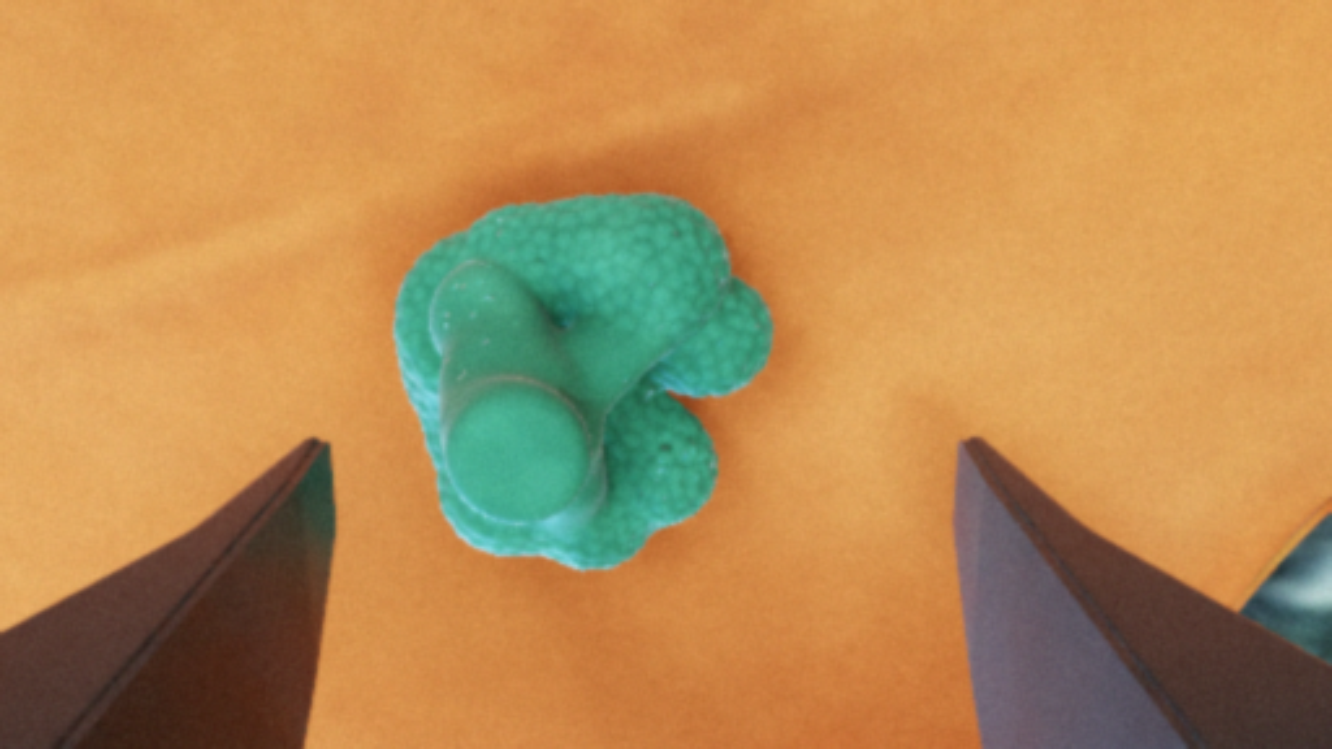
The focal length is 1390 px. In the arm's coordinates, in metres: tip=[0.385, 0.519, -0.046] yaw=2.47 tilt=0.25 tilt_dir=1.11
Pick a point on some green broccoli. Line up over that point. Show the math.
Green broccoli: at (578, 347)
Going straight down, the gripper lands at: (638, 393)
Offset right in the image ≈ -0.008 m
Offset up in the image ≈ 0.013 m
Image right, in the arm's axes = (cos(yaw), sin(yaw)) = (cos(2.47), sin(2.47)) = (-0.783, 0.622)
Image up, in the arm's axes = (-sin(yaw), cos(yaw)) = (-0.622, -0.783)
Move = offset right × image right + offset up × image up = -0.008 × (-0.783, 0.622) + 0.013 × (-0.622, -0.783) = (-0.002, -0.015) m
Target = tip + move = (0.385, 0.519) + (-0.002, -0.015) = (0.383, 0.504) m
Distance to move = √((-0.002)² + (-0.015)²) = 0.015 m
Lined up before the move (within 0.02 m)? 0.015 < 0.02, so yes
